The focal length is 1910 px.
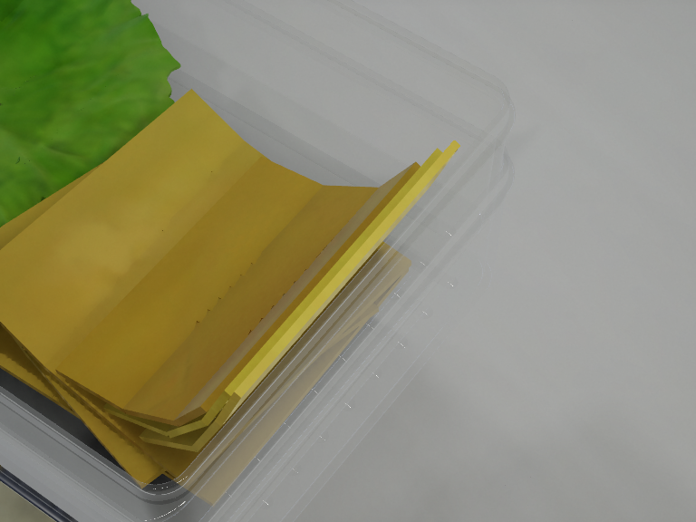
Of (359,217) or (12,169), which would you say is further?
(12,169)

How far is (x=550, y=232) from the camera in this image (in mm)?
519

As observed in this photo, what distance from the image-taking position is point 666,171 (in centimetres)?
52.8

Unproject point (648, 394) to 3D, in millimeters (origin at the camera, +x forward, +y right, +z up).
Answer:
(489, 77, -34)

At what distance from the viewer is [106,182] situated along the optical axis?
0.483 metres

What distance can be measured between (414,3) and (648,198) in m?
0.097

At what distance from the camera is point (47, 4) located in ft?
1.729

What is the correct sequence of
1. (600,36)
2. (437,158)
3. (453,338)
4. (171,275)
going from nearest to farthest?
(437,158) → (171,275) → (453,338) → (600,36)

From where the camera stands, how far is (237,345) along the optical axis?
0.440 m

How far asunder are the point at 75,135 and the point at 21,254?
42 millimetres

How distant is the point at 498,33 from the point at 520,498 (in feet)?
0.497

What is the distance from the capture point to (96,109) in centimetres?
50.2

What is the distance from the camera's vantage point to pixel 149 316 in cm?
46.4

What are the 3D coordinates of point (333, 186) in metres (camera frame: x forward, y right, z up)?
(0.477, -0.004, 0.019)

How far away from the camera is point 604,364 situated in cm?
49.5

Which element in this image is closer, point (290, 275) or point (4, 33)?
point (290, 275)

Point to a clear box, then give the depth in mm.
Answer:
[288, 488], 455 mm

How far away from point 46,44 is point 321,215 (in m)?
0.103
